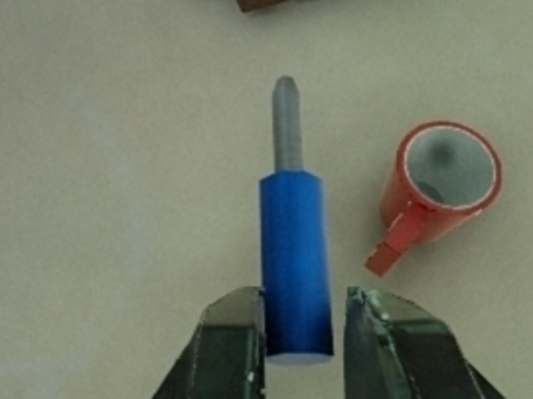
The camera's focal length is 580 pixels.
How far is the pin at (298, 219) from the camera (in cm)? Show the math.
Real span ≈ 1.2 cm
Edges: (261, 222), (325, 218)
Span in pixels = √((325 - 261)² + (222 - 218)²) = 64 px
Depth = focal length · real span / span in pixels = 580 · 1.2 / 64 = 10.9 cm
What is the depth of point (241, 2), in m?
0.19
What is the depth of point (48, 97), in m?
0.18
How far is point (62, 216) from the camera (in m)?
0.17
